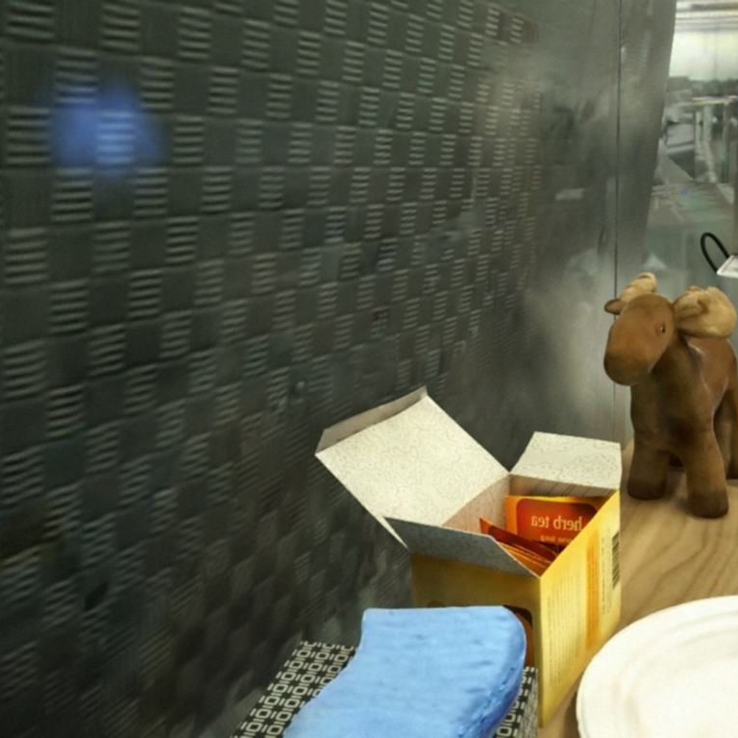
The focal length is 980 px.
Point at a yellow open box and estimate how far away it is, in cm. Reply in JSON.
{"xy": [415, 484], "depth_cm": 51.6}
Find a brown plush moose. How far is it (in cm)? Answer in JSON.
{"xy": [709, 424], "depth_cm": 67.3}
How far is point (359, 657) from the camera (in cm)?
37.8
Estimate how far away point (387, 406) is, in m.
0.537
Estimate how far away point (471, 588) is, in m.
0.465
